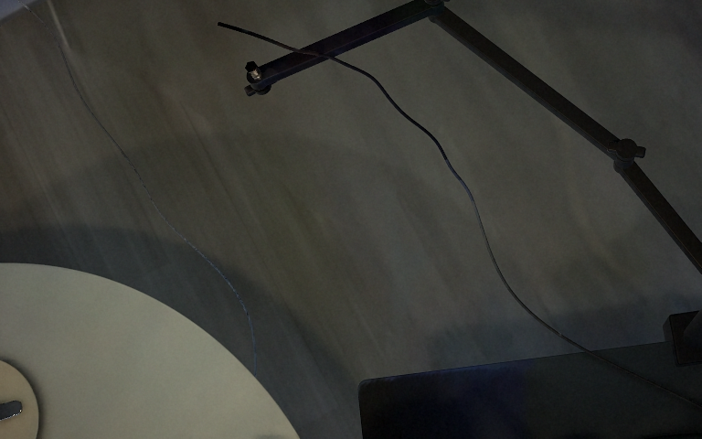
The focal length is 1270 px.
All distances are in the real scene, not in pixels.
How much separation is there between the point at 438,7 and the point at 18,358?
2.963ft

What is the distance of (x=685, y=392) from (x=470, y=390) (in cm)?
29.2

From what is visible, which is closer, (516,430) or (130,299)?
(516,430)

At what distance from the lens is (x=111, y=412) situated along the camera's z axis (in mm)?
1916

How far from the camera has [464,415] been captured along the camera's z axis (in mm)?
1763

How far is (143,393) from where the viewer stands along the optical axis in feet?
6.286

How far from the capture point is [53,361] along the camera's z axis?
1.947m

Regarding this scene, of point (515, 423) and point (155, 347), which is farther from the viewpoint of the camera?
point (155, 347)

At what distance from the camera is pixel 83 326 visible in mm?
1954

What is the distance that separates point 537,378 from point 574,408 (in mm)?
65

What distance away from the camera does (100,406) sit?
1.921 m

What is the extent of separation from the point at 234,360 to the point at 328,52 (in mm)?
608

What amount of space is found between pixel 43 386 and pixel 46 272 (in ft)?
0.585

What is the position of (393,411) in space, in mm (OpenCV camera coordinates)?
(60, 268, 1778)

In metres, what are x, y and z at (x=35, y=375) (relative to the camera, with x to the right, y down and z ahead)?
(-0.484, 0.239, 1.946)

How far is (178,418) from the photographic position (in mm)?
1900

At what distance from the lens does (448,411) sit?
5.800 feet

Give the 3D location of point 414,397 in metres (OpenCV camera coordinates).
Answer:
(0.089, 0.249, 1.779)

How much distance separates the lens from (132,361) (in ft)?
6.333

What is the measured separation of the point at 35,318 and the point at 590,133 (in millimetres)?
958

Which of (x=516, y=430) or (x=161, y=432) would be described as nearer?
(x=516, y=430)
